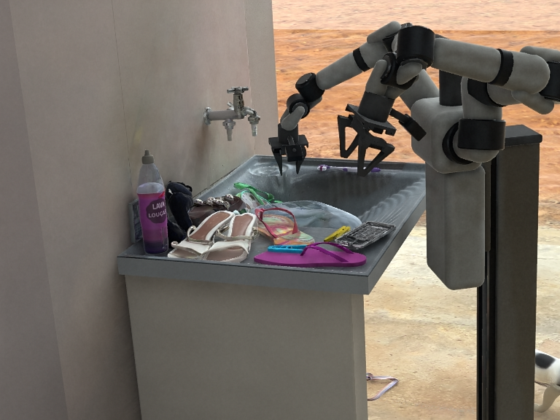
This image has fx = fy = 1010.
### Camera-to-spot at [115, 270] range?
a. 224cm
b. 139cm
a. 224cm

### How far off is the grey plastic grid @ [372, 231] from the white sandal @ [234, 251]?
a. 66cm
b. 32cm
b. 32cm

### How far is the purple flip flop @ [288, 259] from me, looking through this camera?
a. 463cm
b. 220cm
b. 220cm

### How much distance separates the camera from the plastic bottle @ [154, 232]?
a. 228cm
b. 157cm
a. 228cm

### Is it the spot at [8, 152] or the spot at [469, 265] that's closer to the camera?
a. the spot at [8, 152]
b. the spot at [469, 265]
a. the spot at [8, 152]

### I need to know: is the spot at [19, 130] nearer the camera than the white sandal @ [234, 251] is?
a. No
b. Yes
b. Yes

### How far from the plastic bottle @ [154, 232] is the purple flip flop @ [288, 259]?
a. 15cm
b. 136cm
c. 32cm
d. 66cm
c. 32cm

